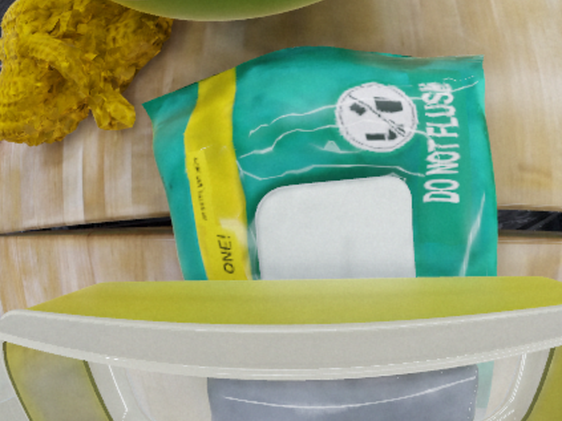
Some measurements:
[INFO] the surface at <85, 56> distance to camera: 142 millimetres
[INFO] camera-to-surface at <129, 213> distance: 182 millimetres
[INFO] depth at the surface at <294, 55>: 117 millimetres
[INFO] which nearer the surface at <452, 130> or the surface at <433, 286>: the surface at <433, 286>
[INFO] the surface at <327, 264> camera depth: 110 millimetres
